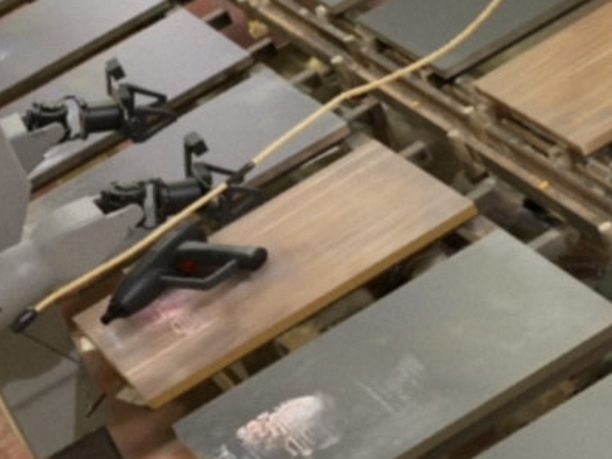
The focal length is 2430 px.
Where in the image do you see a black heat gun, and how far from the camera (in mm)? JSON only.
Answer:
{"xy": [169, 261], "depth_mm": 4128}

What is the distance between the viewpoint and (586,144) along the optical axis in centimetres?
401.4

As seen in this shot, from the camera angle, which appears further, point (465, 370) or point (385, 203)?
point (385, 203)

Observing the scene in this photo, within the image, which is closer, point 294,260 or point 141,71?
point 294,260

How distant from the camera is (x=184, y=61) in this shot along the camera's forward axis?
196.01 inches

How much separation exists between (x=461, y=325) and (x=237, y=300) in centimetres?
49.1

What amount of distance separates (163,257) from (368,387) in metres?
0.63

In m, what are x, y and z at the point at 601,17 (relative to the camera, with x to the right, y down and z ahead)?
(0.534, -0.382, 4.384)

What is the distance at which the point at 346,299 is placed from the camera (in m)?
4.77

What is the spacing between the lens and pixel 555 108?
13.642ft

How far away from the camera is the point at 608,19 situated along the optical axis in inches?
172.00

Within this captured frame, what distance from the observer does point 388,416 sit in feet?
11.63

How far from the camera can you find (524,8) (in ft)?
14.93

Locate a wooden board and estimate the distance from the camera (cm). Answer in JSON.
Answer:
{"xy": [380, 229], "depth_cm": 403.7}

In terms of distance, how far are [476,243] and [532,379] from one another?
42.6 cm

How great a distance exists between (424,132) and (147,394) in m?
1.29

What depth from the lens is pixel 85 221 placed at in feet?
12.78

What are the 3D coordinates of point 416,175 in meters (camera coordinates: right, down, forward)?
(0.189, -0.092, 4.151)

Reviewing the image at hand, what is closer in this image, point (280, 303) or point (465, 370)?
point (465, 370)
